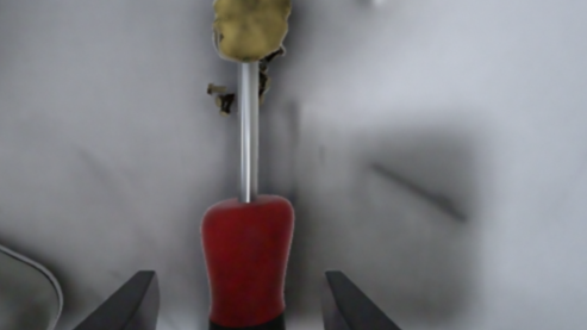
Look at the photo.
- camera to point (329, 39) distance pls
Use centimeters.
- About 11.6 cm
- Point (86, 215) or point (585, 294), which one's closer?
- Point (86, 215)
- What distance is point (461, 74) from the camera at? Use centimeters.
- About 12.2 cm
- For this image, determine the depth of point (64, 236). Use centimeters.
- About 11.6 cm
